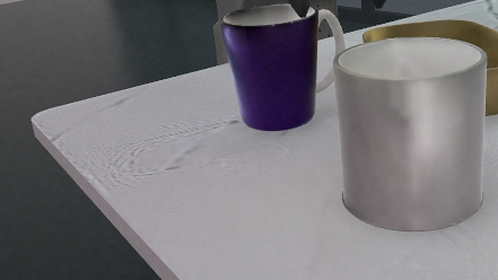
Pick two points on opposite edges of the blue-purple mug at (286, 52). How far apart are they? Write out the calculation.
True size: about 10.6 cm
Endpoints: (275, 4), (303, 125)
Apparent size = sqrt((303 - 275)^2 + (125 - 4)^2) = 124 px
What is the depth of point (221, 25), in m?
0.493
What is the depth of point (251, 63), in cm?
48.6
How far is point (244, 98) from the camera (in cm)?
50.7
